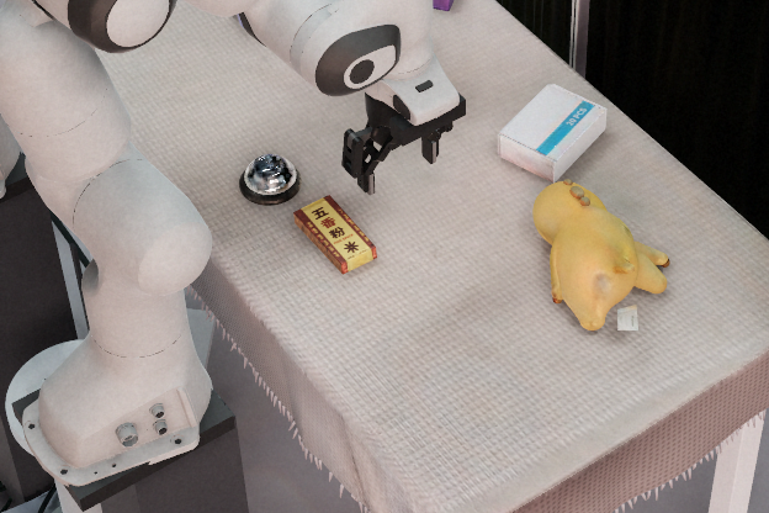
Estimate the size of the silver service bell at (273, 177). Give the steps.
Physical size ≈ 7.4 cm
Edges: (251, 200), (290, 161)
Size in pixels = √((290 - 251)² + (200 - 161)²) = 55 px
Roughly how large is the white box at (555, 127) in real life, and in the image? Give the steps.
Physical size ≈ 13.5 cm
Edges: (518, 166), (584, 98)
Size in pixels = √((584 - 518)² + (166 - 98)²) = 95 px
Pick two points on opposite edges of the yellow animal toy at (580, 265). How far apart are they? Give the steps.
Physical size ≈ 13.1 cm
Edges: (553, 299), (620, 219)
Size in pixels = √((620 - 553)² + (299 - 219)²) = 104 px
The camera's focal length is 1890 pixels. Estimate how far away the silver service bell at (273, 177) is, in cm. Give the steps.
Depth = focal length × physical size / size in pixels = 1890 × 7.4 / 55 = 254.3 cm
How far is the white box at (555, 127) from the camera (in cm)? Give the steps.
Depth = focal length × physical size / size in pixels = 1890 × 13.5 / 95 = 268.6 cm
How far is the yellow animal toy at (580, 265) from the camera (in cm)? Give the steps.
Depth = focal length × physical size / size in pixels = 1890 × 13.1 / 104 = 238.1 cm
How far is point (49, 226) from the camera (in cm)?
260.3
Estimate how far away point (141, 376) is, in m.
2.129
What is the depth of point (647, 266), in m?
2.369
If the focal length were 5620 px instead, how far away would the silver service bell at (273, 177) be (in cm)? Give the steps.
Depth = focal length × physical size / size in pixels = 5620 × 7.4 / 55 = 756.1 cm
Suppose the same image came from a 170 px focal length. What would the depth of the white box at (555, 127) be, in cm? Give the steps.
Depth = focal length × physical size / size in pixels = 170 × 13.5 / 95 = 24.2 cm
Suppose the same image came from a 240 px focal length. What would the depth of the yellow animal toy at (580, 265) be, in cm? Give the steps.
Depth = focal length × physical size / size in pixels = 240 × 13.1 / 104 = 30.2 cm
